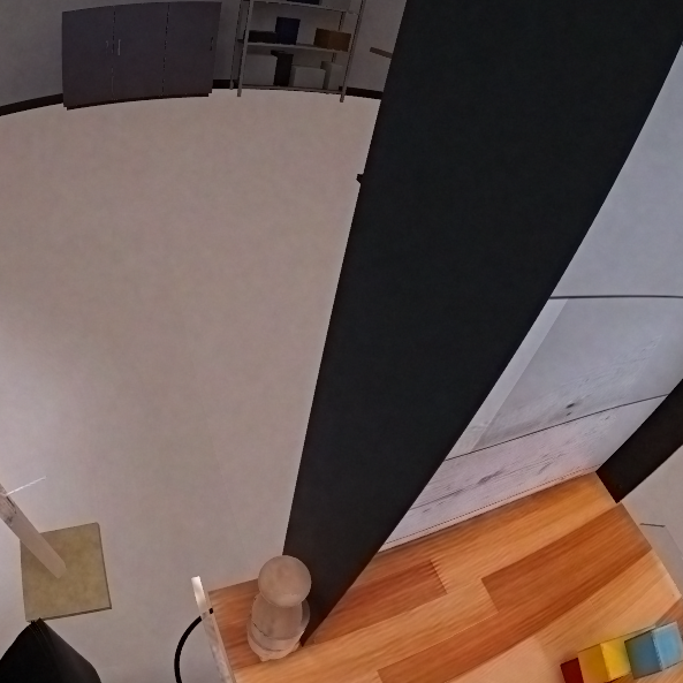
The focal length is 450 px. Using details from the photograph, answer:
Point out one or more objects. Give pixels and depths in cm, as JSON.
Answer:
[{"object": "wooden pin", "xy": [290, 586], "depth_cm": 13.9}, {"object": "blue cube", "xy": [651, 658], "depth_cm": 18.2}, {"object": "yellow block", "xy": [612, 652], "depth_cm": 20.4}]

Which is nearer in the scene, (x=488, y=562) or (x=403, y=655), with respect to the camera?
(x=403, y=655)

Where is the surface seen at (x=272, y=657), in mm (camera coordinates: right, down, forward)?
(-40, 172, 203)

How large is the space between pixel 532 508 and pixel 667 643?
0.177 meters

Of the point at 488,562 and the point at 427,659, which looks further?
the point at 488,562

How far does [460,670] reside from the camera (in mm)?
238

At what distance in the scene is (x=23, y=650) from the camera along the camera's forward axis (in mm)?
253

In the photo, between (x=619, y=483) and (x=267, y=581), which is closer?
(x=267, y=581)

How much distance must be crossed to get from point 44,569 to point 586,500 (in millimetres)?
897

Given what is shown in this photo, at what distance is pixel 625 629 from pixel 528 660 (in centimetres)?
11.0

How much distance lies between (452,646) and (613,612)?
0.161 metres

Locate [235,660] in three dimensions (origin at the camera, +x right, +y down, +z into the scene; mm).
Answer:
(-68, 195, 223)

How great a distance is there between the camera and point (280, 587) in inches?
5.46

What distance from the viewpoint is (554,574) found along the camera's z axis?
1.001 feet

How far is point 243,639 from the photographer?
0.771 feet

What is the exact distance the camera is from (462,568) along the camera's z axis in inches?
11.80

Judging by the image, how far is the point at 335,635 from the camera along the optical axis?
0.814ft

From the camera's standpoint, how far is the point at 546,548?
323 mm
